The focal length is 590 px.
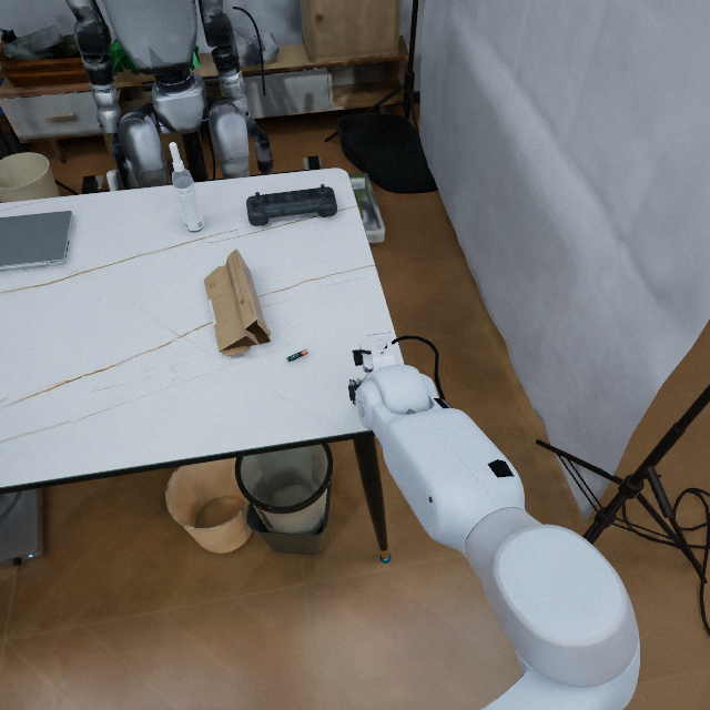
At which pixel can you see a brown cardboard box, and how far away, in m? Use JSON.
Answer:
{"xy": [235, 310], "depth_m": 1.185}

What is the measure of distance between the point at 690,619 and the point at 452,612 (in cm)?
63.5

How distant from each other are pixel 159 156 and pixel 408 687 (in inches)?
59.20

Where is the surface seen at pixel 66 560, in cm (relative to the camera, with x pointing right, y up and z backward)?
(-81.6, -58.1, -167.4)

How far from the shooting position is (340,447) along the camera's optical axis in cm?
189.2

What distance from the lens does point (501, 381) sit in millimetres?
2049

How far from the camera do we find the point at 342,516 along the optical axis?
5.754 ft

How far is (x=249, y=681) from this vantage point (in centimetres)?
149.1

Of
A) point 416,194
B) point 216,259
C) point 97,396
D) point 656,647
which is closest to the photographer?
point 97,396

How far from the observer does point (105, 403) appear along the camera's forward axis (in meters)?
1.10

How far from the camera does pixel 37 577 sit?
1.65 meters

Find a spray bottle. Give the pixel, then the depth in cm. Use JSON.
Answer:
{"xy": [192, 210], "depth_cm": 133.0}

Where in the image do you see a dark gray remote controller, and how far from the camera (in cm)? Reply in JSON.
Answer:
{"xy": [254, 205], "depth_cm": 138.3}

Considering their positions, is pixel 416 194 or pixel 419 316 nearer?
pixel 419 316

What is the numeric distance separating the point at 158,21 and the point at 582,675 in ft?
4.71

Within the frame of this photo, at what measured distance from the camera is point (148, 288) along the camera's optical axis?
127.3 cm

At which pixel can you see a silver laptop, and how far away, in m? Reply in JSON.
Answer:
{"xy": [22, 244], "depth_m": 1.331}

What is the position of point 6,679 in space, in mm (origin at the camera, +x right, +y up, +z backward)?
(-879, -818, -1494)

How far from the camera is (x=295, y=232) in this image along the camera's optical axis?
138.3cm

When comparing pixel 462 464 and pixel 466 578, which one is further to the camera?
pixel 466 578

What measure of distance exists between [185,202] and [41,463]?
62.0 cm
